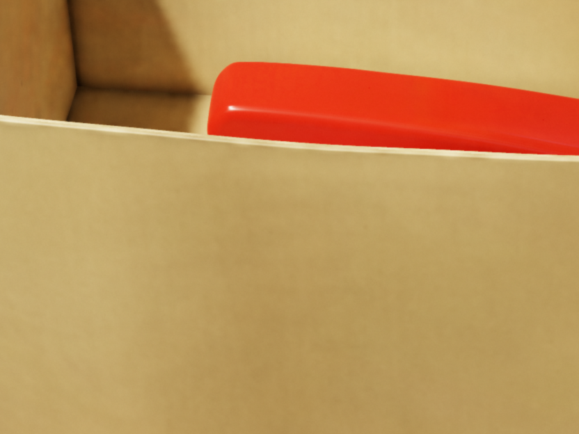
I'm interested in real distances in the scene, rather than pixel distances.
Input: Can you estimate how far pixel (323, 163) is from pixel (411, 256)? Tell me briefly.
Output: They're about 27 millimeters apart.
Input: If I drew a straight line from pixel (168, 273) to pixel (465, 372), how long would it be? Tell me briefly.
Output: The distance is about 61 millimeters.
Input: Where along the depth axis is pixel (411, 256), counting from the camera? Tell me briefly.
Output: Around 405 millimeters.
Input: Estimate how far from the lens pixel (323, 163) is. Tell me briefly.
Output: Looks like 392 millimeters.
